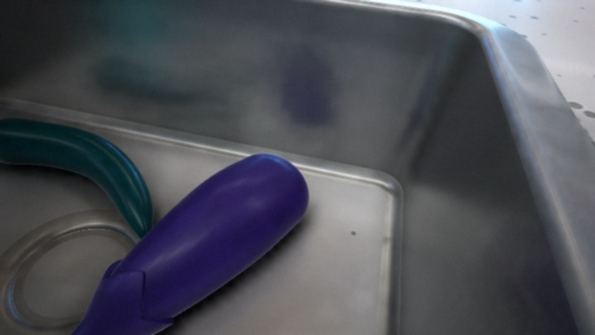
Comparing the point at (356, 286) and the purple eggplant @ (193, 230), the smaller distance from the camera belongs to the purple eggplant @ (193, 230).
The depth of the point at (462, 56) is 0.120 m.
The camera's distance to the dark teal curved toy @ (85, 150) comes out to 0.144 m.
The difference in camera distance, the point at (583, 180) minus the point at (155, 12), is -0.078 m.
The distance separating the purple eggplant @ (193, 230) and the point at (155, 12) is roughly 0.089 m.
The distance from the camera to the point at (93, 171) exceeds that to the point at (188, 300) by 0.039 m.
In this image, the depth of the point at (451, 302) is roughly 0.080 m.
